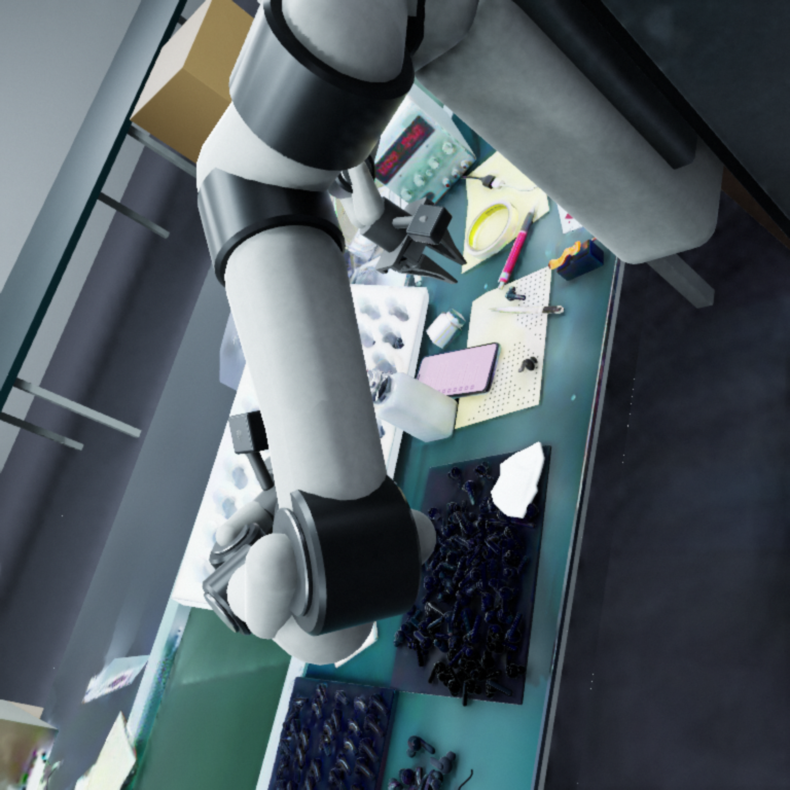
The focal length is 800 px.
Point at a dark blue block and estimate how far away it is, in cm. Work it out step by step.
Pixel: (580, 257)
Endpoints: (556, 268), (600, 248)
Size in pixels = sqrt((600 - 556)^2 + (268 - 248)^2) = 48 px
True size ≈ 6.0 cm
Distance = focal length * true size / size in pixels = 800 * 6.0 / 48 = 100.0 cm
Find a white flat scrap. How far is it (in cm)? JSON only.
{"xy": [508, 490], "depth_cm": 93.2}
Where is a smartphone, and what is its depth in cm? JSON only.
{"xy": [469, 375], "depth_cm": 109.2}
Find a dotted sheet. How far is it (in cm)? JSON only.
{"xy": [498, 327], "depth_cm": 110.3}
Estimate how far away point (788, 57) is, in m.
0.509
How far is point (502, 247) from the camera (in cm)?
117.3
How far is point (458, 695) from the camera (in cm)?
88.3
